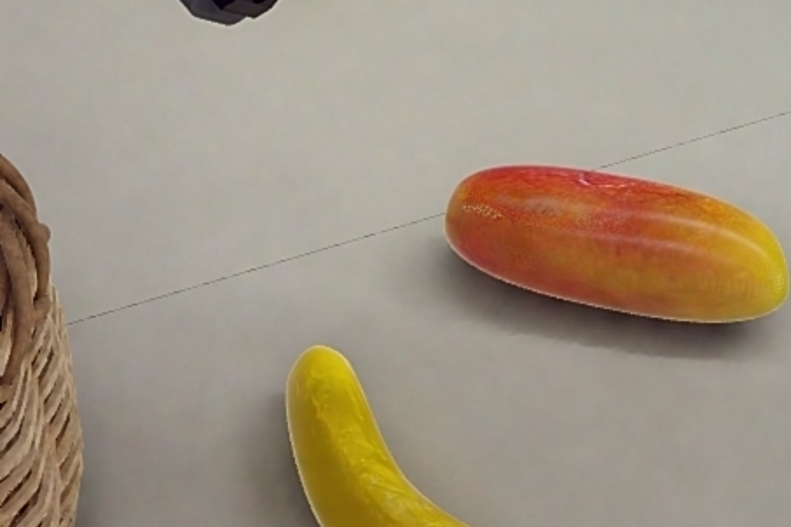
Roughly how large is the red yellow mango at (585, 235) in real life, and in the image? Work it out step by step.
True span ≈ 11.6 cm
Endpoints: (447, 208), (789, 276)
Span in pixels = √((789 − 447)² + (276 − 208)²) = 349 px
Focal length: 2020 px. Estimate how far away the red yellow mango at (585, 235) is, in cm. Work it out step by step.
Distance from the camera = focal length × true span / span in pixels = 2020 × 11.6 / 349 = 67.1 cm
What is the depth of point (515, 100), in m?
0.787
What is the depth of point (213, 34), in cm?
82.7
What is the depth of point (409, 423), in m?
0.648
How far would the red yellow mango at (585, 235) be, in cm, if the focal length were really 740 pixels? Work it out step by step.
Distance from the camera = focal length × true span / span in pixels = 740 × 11.6 / 349 = 24.6 cm
